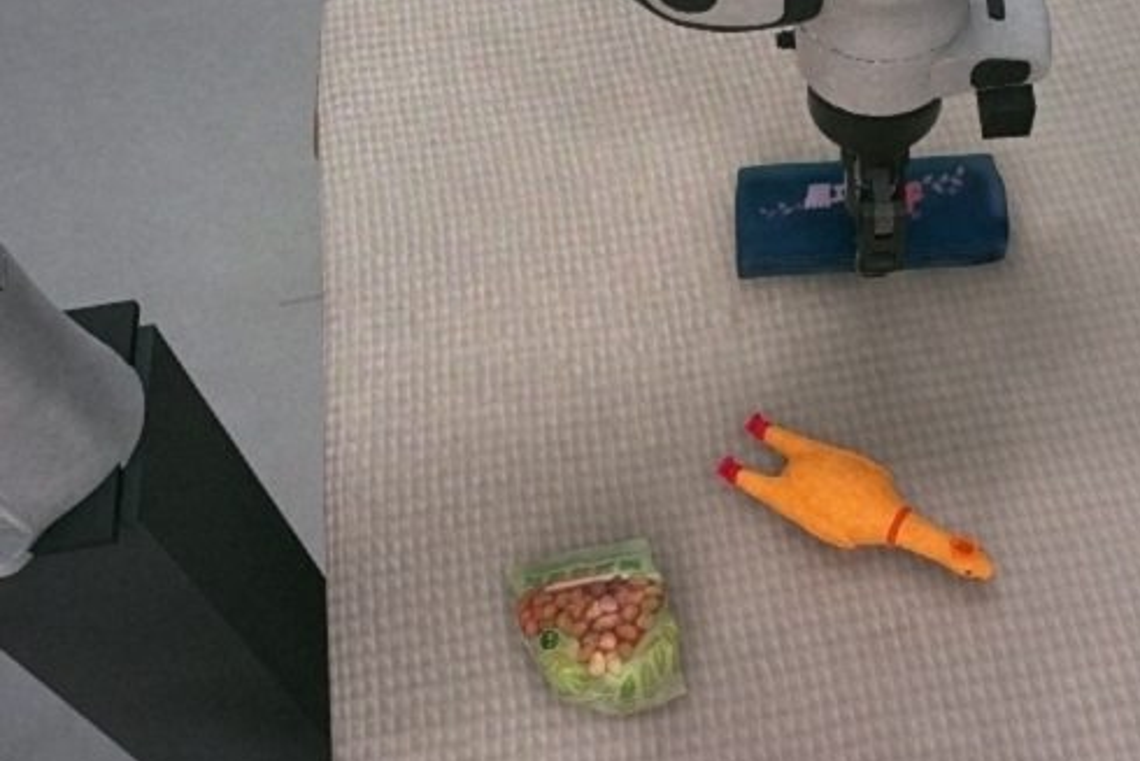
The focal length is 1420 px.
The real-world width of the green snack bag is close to 7.6 centimetres.
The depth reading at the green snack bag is 74.2 centimetres.
